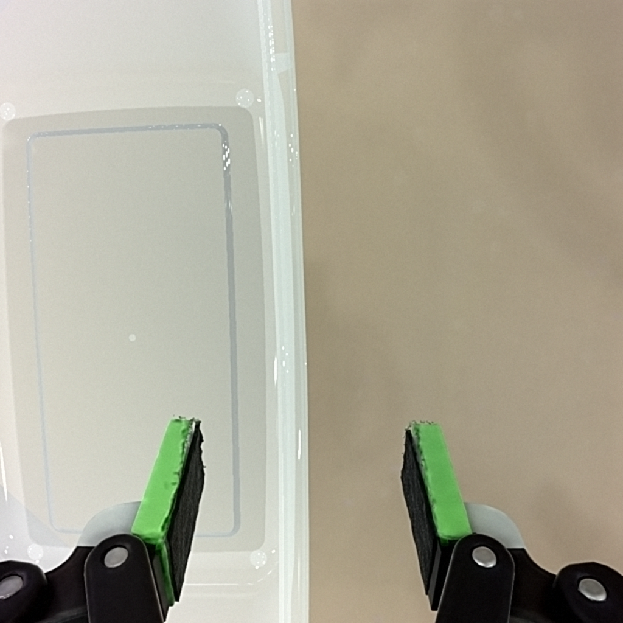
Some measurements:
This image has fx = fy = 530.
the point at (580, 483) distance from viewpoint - 285 mm
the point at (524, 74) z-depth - 272 mm
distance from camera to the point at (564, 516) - 288 mm
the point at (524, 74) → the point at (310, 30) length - 113 mm
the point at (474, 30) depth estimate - 273 mm
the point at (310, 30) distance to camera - 280 mm
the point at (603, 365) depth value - 280 mm
